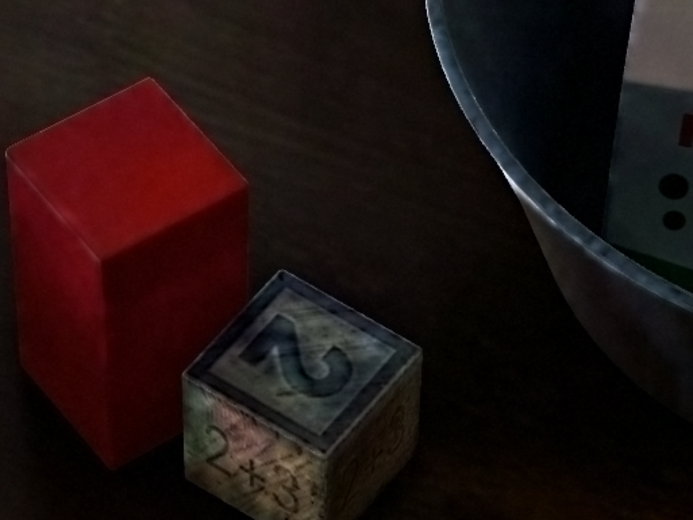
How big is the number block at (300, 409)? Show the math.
Actual size ≈ 4.1 cm
Edges: (241, 511), (358, 312)
Size in pixels = √((358 - 241)² + (511 - 312)²) = 231 px
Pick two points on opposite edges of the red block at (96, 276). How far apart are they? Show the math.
Actual size ≈ 4.2 cm
Edges: (14, 282), (248, 265)
Size in pixels = √((248 - 14)² + (282 - 265)²) = 235 px
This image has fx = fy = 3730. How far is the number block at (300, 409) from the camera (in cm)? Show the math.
Distance from the camera = focal length × actual size / size in pixels = 3730 × 4.1 / 231 = 66.2 cm
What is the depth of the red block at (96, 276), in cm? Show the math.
Distance from the camera = focal length × actual size / size in pixels = 3730 × 4.2 / 235 = 66.7 cm
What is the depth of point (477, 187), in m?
0.70
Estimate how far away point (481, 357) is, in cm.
67.9
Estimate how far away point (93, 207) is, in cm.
61.9
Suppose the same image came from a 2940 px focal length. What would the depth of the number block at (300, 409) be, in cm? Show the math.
Distance from the camera = focal length × actual size / size in pixels = 2940 × 4.1 / 231 = 52.2 cm
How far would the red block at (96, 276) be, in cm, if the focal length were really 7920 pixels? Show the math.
Distance from the camera = focal length × actual size / size in pixels = 7920 × 4.2 / 235 = 141.5 cm
